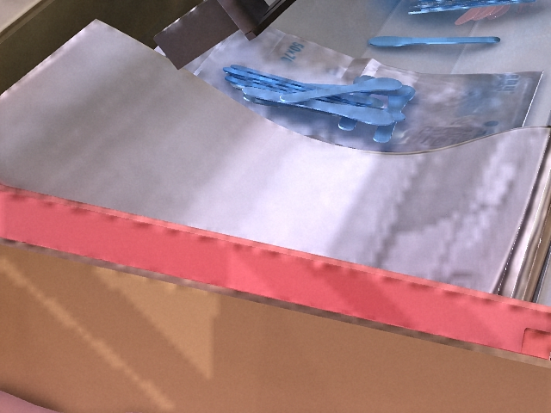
How far from the camera would you say the blue spatula at x=369, y=114 is? Say it as you would aloud.
one thousand one hundred thirty-two millimetres
Please estimate how far the blue spatula at x=369, y=114 lies from pixel x=542, y=190. Say it as you would aloud.
two hundred five millimetres
How much more distant than pixel x=542, y=190 is pixel x=255, y=66? Say it as you would aloud.
two hundred forty-three millimetres
Camera-to-pixel x=159, y=343 range? Say it as you would aloud.
six hundred seventy-eight millimetres
Depth reading at pixel x=66, y=154? Say it as you would aloud.
nine hundred sixty millimetres
